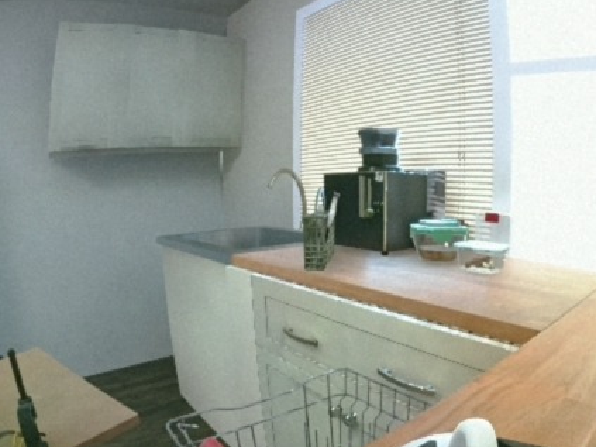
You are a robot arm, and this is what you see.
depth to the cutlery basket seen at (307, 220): 105 centimeters
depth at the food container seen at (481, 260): 92 centimeters
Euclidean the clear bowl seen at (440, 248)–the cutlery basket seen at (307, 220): 36 centimeters
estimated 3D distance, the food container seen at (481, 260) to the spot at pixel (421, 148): 68 centimeters
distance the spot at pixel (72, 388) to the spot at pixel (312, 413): 61 centimeters
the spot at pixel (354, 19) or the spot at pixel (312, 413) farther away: the spot at pixel (354, 19)
